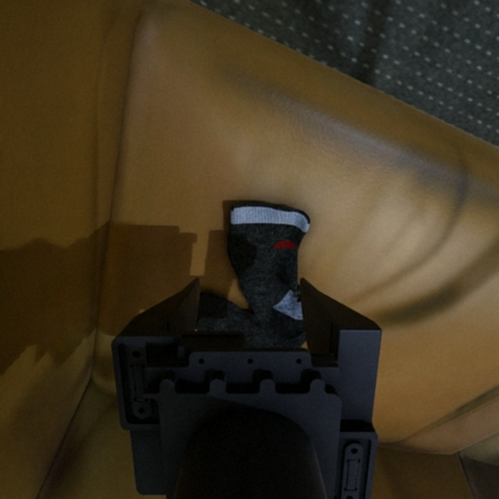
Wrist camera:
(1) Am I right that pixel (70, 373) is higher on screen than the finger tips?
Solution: No.
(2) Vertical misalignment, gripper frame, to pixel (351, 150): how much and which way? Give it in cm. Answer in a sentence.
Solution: Relative to where the jaws point in the wrist view, pixel (351, 150) is 10.1 centimetres up.
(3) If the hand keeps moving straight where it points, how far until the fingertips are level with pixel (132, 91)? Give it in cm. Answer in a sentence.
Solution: Along where the gripper points, the separation between its tips and pixel (132, 91) is 3.9 centimetres.
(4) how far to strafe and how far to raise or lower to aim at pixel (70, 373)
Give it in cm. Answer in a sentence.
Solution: In the plane at right angles to the fingers, the tool must move to align with pixel (70, 373) by 20.6 centimetres left and 13.8 centimetres down.
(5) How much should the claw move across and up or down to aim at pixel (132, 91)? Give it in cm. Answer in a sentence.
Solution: For a straight-on approach to pixel (132, 91), shift the end effector 9.0 centimetres left and 14.3 centimetres up.
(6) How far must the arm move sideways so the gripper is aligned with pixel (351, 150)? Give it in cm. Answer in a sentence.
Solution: The lateral shift required before the jaws line up with pixel (351, 150) is 8.2 centimetres right.
